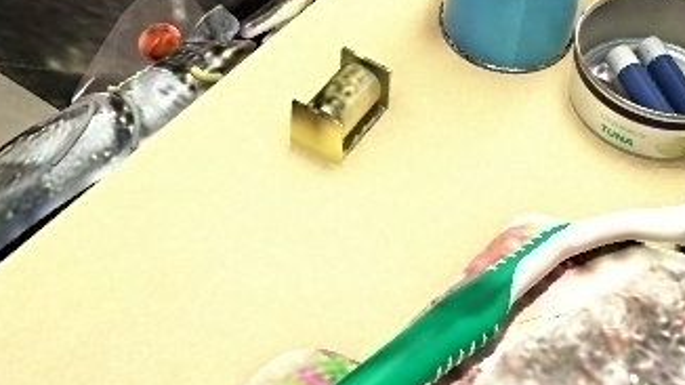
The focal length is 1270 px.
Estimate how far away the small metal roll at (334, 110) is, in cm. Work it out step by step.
Real size: about 4.9 cm
Edges: (303, 147), (375, 62)
Size in the image = sqrt((375 - 303)^2 + (147 - 62)^2) = 111 px
Distance = focal length * real size / size in the image = 1270 * 4.9 / 111 = 56.1 cm
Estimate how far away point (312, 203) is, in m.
0.54
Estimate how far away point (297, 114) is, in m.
0.55
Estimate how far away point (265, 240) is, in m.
0.52
